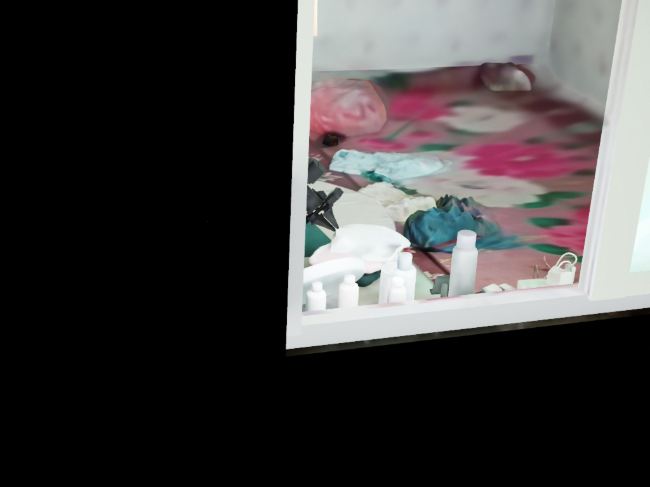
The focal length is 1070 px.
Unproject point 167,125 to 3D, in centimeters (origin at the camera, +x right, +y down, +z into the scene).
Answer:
(-33.4, -24.9, 227.1)

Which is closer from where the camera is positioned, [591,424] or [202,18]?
[202,18]

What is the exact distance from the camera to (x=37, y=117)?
218.0cm

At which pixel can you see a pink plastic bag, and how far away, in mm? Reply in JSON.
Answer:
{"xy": [348, 106], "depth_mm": 4987}

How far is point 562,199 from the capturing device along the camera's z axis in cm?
434.4

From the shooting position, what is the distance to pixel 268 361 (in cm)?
258.0

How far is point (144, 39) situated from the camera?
7.168 ft

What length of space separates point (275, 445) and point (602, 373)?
92.5 cm

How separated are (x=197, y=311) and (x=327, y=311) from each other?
443mm

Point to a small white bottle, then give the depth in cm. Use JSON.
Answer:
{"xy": [350, 300], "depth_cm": 288.7}

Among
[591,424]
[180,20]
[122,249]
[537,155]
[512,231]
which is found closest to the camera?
[180,20]

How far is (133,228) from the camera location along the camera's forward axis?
7.675 feet

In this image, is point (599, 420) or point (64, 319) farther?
point (599, 420)

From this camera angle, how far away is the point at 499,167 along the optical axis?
4.669 meters

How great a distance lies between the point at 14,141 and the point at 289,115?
582mm

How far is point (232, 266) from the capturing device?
8.035 ft

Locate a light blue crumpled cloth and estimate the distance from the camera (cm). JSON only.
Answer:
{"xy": [425, 163], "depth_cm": 451.3}

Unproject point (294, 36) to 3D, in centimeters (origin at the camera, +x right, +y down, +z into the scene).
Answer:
(-6.4, -44.1, 228.0)

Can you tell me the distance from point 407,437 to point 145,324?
2.596 feet

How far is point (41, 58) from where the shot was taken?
213.7cm
